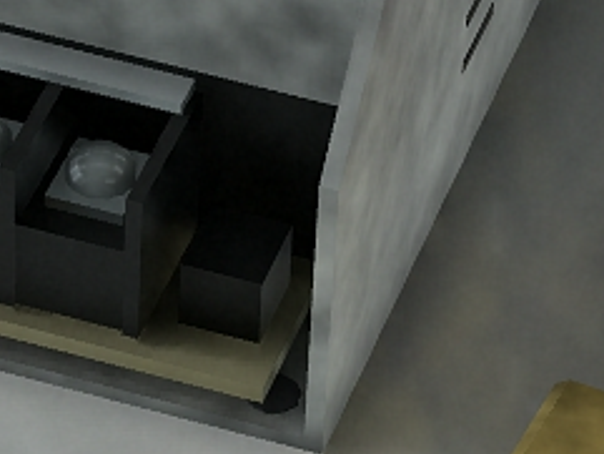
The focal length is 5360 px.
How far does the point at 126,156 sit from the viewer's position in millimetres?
437

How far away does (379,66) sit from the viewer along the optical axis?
16.58 inches

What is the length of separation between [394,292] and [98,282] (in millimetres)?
28

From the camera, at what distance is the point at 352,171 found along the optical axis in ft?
1.379

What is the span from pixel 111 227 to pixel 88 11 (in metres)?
0.018

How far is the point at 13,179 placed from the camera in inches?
16.97

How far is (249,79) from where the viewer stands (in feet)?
1.430

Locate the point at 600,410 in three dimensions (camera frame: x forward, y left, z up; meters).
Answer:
(0.401, -0.022, -0.014)

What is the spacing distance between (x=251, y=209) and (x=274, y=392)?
0.054 feet

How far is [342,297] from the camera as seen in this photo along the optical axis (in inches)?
16.86

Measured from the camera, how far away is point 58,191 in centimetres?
43.6

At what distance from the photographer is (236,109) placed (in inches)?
17.29

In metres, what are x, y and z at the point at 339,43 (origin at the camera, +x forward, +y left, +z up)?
(0.431, -0.003, 0.015)

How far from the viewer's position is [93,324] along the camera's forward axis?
0.439 metres

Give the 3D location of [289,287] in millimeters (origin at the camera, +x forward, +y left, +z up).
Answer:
(444, 1, -5)

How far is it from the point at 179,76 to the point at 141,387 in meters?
0.026
